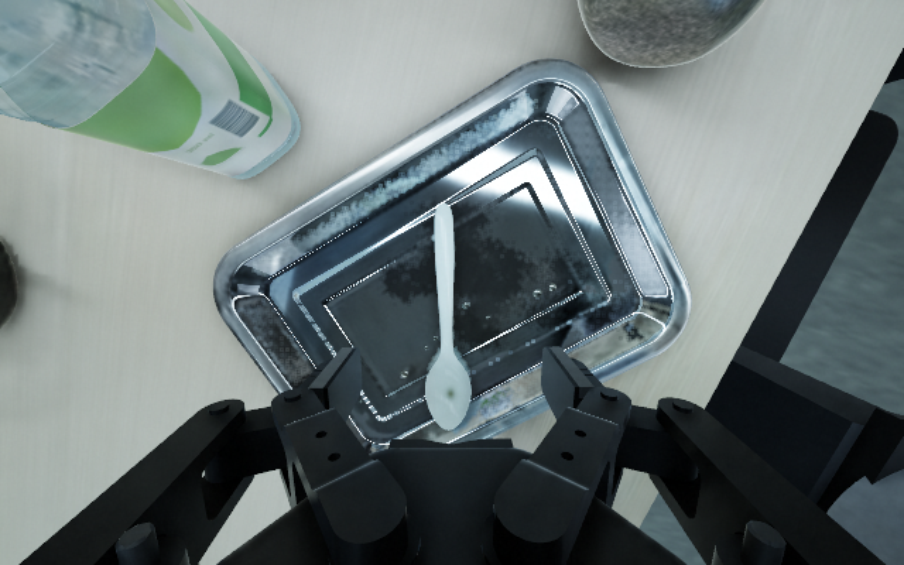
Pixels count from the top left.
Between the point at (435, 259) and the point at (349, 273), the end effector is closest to the point at (435, 259).
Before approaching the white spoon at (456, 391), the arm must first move 0.4 cm right and 5.3 cm down.
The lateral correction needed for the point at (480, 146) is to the right.
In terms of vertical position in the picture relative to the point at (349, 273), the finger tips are further down.
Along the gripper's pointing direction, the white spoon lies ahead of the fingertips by 6.6 cm.
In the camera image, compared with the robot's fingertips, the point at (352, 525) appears lower.
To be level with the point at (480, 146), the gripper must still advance 6.8 cm.
